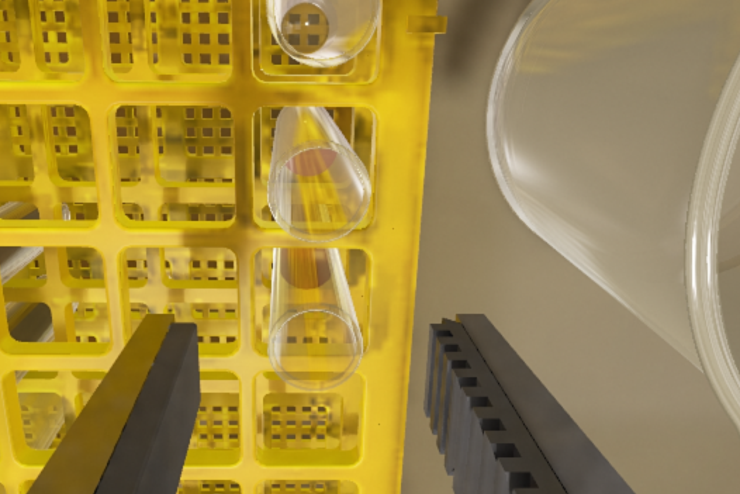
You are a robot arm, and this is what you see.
Question: Vertically, in the tool's frame, how far is it from the tool tip's line to pixel <76, 147> (centimeters)?
Answer: 1.7 up

Question: How far should the fingers shift up or down, in the wrist frame, to be in line with pixel <221, 116> (centimeters)?
Answer: 2.4 up

Question: Estimate the left/right move needed to align the gripper with the tube at <324, 325>. Give it in centimeters.
Answer: 0.2 right

Question: Please report the left/right offset of pixel <76, 147> from the gripper. Give it in centimeters.
Answer: 5.4 left

Question: Please report the left/right offset of pixel <221, 116> from the gripper. Give it in centimeters.
Answer: 1.9 left

Question: how far forward must the claw go to be level with the tube at <324, 325>
Give it in centimeters.
Answer: 1.9

Question: Range to pixel <76, 147> (centimeters)?
Answer: 15.4

Question: From the fingertips, how far forward (along the gripper axis) is pixel <221, 116> (centimeters)?
Answer: 8.0

